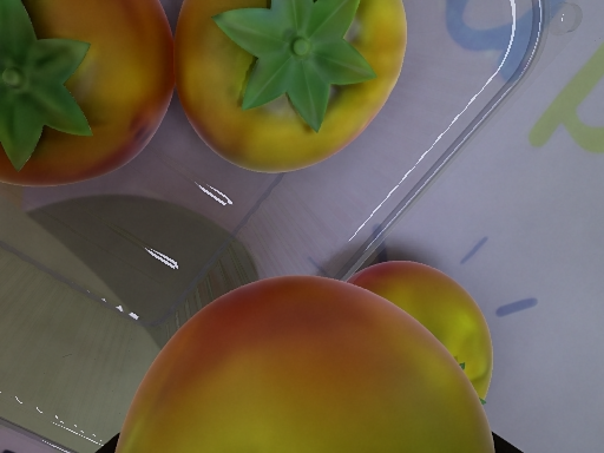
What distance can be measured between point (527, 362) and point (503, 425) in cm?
4.1

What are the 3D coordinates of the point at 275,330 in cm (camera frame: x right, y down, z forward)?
(-0.4, 1.7, 7.7)

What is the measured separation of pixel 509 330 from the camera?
244mm

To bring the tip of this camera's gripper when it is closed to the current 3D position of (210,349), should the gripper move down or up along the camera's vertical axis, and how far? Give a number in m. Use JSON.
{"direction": "up", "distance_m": 0.027}

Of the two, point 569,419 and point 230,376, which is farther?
point 569,419

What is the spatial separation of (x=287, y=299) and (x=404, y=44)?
0.305ft

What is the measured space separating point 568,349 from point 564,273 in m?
0.046

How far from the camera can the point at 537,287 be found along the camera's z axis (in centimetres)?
23.7

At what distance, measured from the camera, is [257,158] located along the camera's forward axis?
14.5 centimetres

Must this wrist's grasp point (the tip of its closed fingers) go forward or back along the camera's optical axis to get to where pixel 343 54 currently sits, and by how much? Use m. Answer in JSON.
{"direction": "forward", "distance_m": 0.023}

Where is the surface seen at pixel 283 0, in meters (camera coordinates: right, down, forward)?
(-0.005, -0.056, 0.120)

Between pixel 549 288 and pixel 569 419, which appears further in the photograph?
pixel 569 419

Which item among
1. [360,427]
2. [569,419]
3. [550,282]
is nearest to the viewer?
[360,427]

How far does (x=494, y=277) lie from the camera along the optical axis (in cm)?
23.2

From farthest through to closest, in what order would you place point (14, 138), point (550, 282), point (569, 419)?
point (569, 419)
point (550, 282)
point (14, 138)

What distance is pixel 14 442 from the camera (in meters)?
0.229

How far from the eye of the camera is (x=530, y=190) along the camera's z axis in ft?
0.715

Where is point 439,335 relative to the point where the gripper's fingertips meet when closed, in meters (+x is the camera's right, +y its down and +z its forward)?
(0.050, -0.008, 0.069)

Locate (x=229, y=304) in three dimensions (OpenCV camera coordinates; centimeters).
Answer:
(-1.3, 1.4, 8.7)

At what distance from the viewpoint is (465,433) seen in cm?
7.3

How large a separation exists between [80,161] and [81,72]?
2.7cm

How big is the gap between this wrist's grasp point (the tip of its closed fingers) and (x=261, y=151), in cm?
7.9

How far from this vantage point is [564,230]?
22.8 cm

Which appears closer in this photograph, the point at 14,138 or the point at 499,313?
the point at 14,138

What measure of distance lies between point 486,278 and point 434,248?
1.28 inches

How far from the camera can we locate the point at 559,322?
0.808ft
